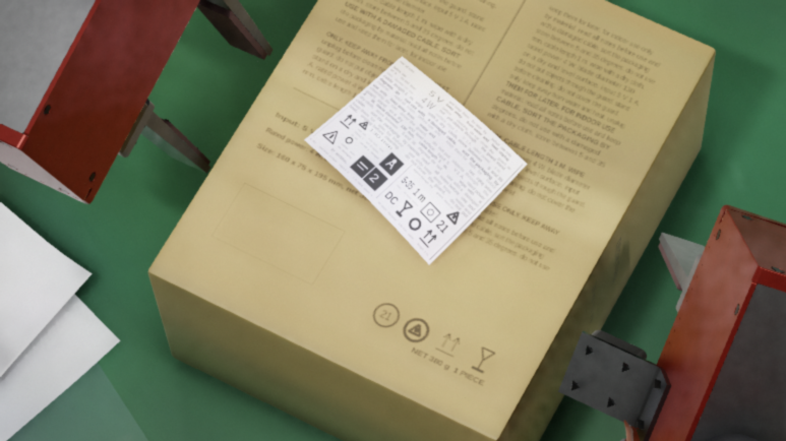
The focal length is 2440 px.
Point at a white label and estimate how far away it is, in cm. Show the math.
Pixel: (377, 136)
Opposite edges: (369, 200), (463, 106)
Apparent size = √((463 − 369)² + (200 − 106)²) = 133 px
Actual size ≈ 6.1 cm
Depth = focal length × actual size ÷ apparent size = 2440 × 6.1 ÷ 133 = 111.9 cm
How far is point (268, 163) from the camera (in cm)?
107.4
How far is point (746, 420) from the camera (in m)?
0.907
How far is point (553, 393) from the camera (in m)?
1.096
